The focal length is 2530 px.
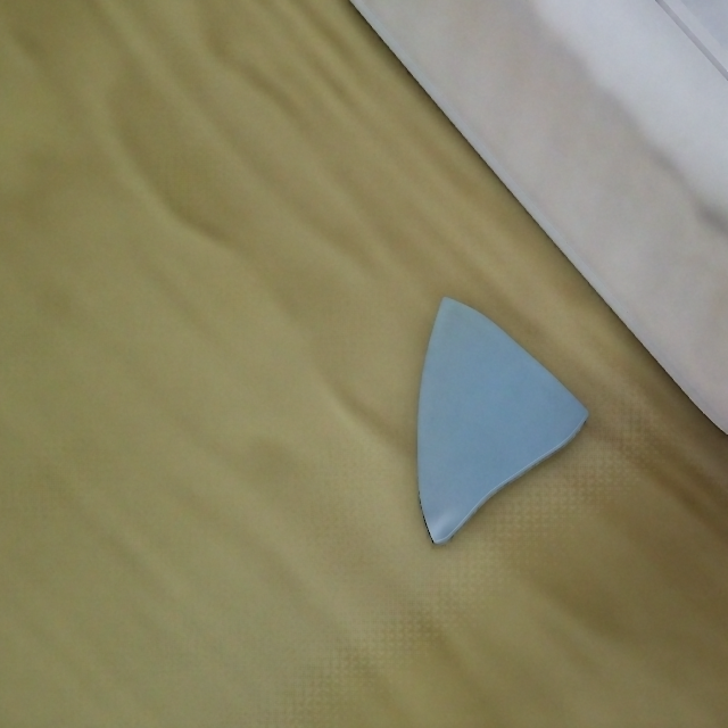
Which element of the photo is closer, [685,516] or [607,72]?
[607,72]

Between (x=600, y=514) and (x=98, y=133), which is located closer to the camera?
(x=600, y=514)

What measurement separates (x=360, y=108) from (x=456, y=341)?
6.0 cm

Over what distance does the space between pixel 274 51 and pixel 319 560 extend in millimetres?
117

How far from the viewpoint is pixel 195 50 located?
555mm

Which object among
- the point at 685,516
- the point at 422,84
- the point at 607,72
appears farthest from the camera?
the point at 422,84

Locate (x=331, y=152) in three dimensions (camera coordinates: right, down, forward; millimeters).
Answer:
(-7, -46, 545)

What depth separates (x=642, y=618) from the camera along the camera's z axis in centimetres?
50.7

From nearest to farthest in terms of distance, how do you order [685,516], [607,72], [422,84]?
[607,72], [685,516], [422,84]

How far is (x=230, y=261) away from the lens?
53.6 cm

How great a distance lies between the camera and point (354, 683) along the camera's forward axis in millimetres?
503

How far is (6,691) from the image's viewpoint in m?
0.504

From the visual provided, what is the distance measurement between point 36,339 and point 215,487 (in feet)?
0.166

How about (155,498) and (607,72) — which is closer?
(607,72)

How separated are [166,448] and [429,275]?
0.219 ft

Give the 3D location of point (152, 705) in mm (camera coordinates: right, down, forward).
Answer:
(-42, 68, 502)

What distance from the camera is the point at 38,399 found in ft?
1.726

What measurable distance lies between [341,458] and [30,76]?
11.2cm

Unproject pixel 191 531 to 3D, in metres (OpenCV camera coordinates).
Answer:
(-0.035, 0.034, 0.515)

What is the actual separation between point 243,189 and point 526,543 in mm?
99

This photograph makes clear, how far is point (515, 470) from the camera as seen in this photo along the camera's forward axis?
0.514 metres

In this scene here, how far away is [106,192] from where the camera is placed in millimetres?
543

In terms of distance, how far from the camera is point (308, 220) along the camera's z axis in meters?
0.539
